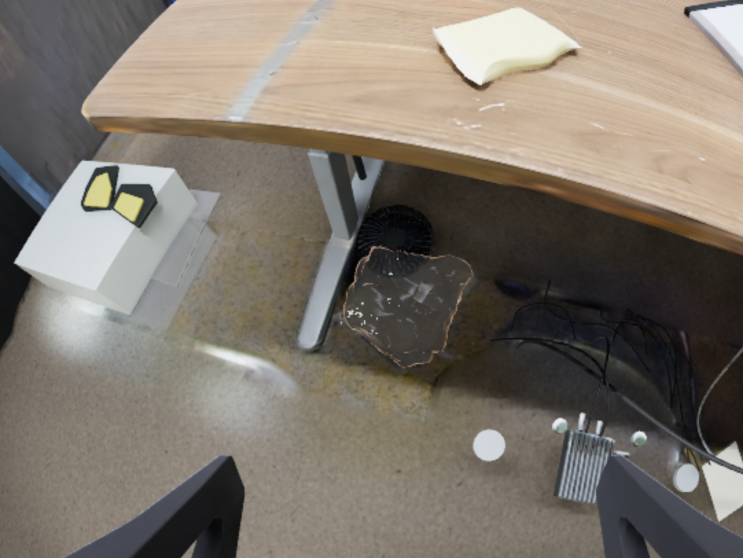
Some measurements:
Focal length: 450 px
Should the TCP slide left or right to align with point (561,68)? Pretty sure it's right.
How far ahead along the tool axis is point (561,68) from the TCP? Approximately 32.0 cm.
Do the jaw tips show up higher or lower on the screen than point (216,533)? In the picture, the jaw tips appear higher than point (216,533).
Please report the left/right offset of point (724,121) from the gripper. Something like 27.6 cm to the right.
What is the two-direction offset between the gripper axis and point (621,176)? The gripper should go 14.3 cm to the right and 3.0 cm up.
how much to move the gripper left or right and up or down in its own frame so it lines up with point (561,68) To center point (561,68) on the tool axis, the gripper moves 12.0 cm to the right and 10.7 cm up.
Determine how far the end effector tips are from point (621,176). Estimated at 27.1 cm.
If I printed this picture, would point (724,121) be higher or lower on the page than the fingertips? In the picture, point (724,121) appears higher than the fingertips.
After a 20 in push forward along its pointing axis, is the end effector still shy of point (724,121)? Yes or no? no
